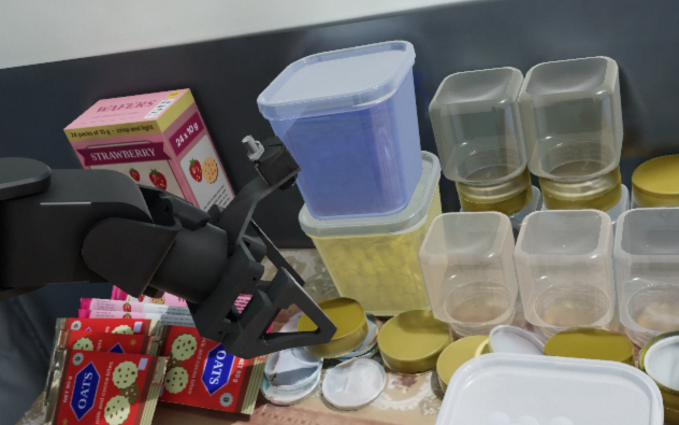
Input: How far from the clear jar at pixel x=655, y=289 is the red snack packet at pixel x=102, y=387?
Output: roughly 43.0 cm
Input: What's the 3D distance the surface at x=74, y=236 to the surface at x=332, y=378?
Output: roughly 23.3 cm
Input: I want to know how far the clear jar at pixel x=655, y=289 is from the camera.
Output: roughly 48.4 cm
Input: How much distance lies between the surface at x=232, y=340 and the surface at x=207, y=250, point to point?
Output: roughly 6.4 cm
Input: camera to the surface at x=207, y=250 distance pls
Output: roughly 50.2 cm
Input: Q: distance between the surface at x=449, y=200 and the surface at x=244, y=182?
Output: roughly 20.5 cm
